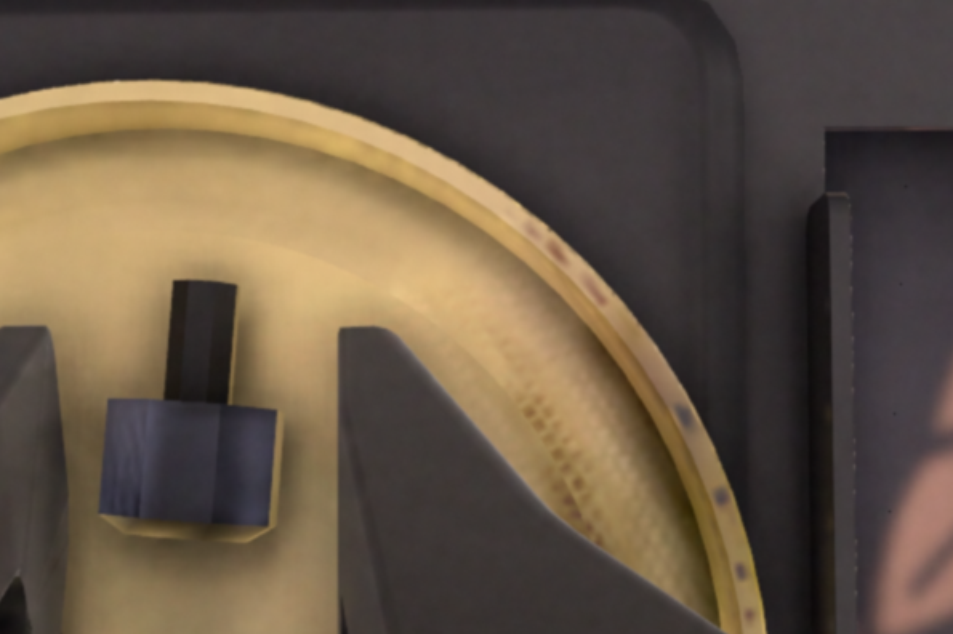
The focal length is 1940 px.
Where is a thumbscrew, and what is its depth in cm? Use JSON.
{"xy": [215, 474], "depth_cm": 10.5}
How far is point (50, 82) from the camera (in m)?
0.119
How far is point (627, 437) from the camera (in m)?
0.114
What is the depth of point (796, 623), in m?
0.115
